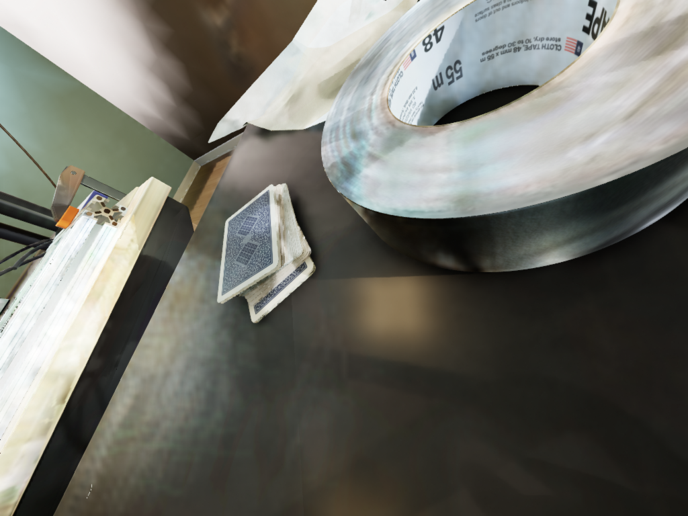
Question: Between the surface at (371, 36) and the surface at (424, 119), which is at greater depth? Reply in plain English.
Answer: I think the surface at (371, 36).

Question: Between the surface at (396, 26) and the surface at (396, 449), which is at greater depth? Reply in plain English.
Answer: I think the surface at (396, 26).

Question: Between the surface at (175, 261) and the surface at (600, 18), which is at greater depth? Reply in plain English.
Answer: I think the surface at (175, 261).

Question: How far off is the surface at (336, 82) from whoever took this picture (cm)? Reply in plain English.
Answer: Maybe 25.2 centimetres.

